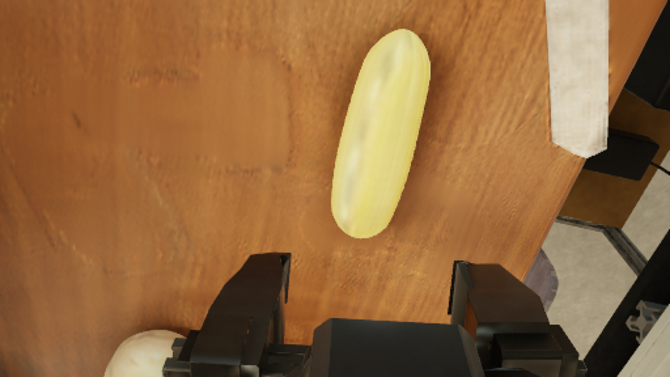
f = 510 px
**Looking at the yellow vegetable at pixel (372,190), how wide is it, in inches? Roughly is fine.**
1 in

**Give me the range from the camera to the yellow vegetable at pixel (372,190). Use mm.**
205 mm

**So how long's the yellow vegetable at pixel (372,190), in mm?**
87 mm

